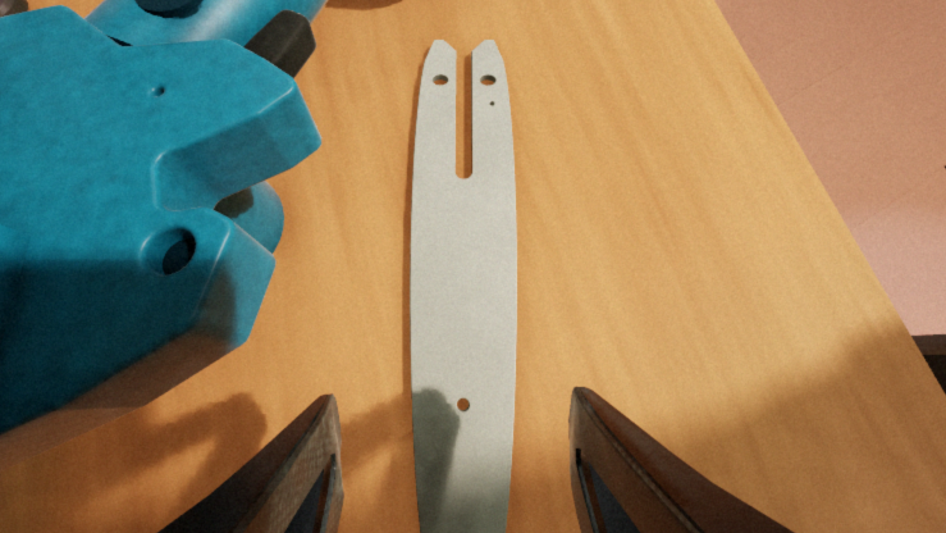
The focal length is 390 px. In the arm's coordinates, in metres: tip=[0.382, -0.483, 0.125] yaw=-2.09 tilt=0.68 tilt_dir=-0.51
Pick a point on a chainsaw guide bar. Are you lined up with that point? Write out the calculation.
Chainsaw guide bar: pixel (474, 333)
Going straight down, the gripper lands at: (450, 398)
Error right in the picture: about 0.008 m
Error up in the picture: about 0.020 m
Picture right, in the arm's axes = (cos(yaw), sin(yaw)) = (cos(-2.09), sin(-2.09)) = (-0.496, -0.868)
Picture up, in the arm's axes = (-sin(yaw), cos(yaw)) = (0.868, -0.496)
Move = error right * picture right + error up * picture up = 0.008 * (-0.496, -0.868) + 0.020 * (0.868, -0.496) = (0.013, -0.017) m
Goal = tip + move = (0.382, -0.483) + (0.013, -0.017) = (0.395, -0.500) m
Length of the move = sqrt(0.013^2 + (-0.017)^2) = 0.021 m
Lined up (within 0.02 m)? 0.021 >= 0.02, so no
